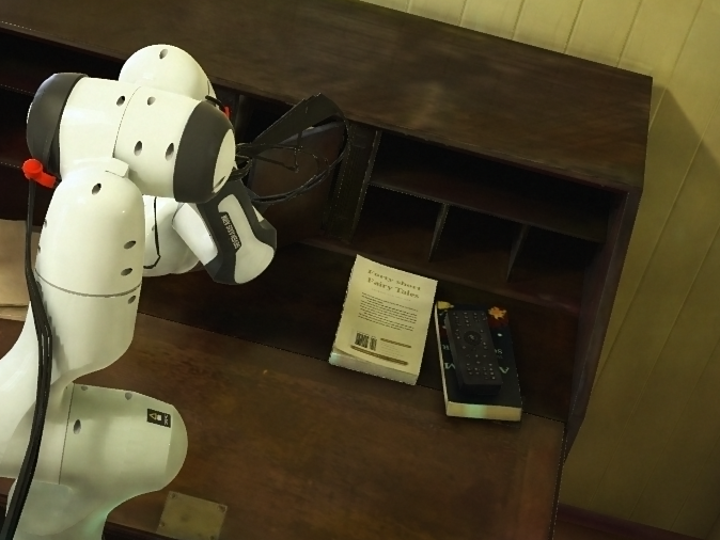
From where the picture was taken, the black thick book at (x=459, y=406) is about 8 feet away.
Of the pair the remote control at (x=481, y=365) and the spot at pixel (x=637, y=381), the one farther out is the spot at pixel (x=637, y=381).
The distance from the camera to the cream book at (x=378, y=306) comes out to 8 feet.
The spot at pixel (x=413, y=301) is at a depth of 8 feet.
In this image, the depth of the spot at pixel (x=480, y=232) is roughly 9 feet.
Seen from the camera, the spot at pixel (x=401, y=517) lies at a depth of 7 feet.
